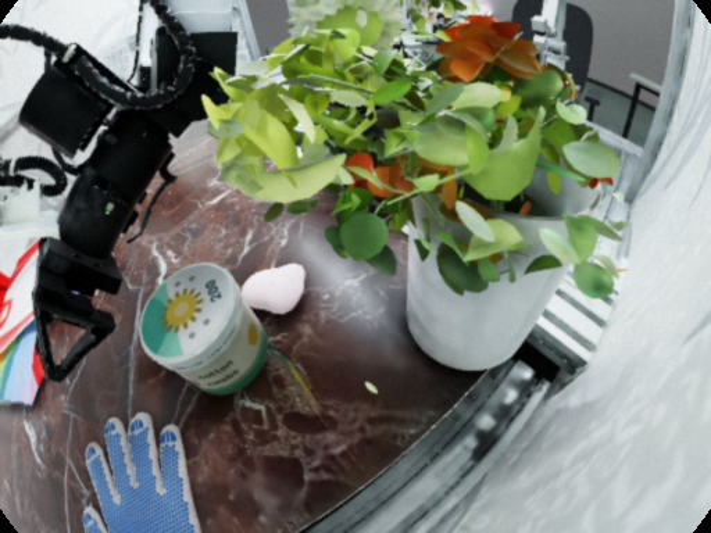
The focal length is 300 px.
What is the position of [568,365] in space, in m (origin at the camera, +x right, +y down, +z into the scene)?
(0.180, 0.084, 0.195)

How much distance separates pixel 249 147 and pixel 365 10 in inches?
3.89

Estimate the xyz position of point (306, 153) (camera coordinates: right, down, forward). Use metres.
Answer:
(-0.012, -0.027, 0.067)

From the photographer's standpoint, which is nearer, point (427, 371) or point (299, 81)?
point (299, 81)

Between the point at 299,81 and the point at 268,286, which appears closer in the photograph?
the point at 299,81

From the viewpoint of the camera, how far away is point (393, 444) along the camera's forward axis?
0.547 ft

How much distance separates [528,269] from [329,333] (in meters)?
0.164

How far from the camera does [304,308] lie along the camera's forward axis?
0.247 m

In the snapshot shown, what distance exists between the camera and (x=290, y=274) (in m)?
0.253

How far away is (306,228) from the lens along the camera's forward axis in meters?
0.317

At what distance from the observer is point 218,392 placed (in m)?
0.194

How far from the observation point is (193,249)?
0.323 meters

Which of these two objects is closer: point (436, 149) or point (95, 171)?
point (436, 149)

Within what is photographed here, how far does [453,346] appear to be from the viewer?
0.556 ft

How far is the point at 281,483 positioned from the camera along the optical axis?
0.155m

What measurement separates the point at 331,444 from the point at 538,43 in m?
0.837

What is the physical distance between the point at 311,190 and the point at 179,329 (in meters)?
0.143
